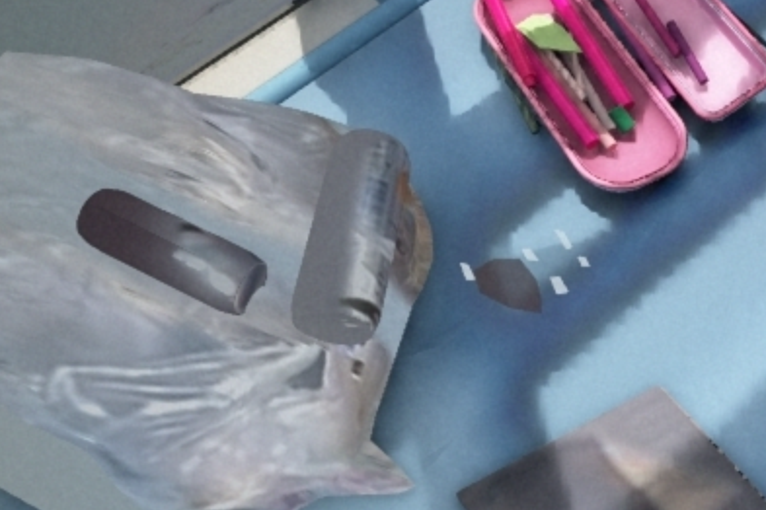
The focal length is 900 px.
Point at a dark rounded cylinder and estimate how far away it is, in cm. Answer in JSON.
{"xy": [215, 279], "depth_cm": 56.5}
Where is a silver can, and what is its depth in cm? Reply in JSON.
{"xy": [355, 203], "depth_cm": 59.9}
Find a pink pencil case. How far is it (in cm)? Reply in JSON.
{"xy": [696, 45], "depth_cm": 76.0}
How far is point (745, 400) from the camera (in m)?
0.63
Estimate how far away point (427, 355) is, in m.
0.66
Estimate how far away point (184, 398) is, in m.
0.56
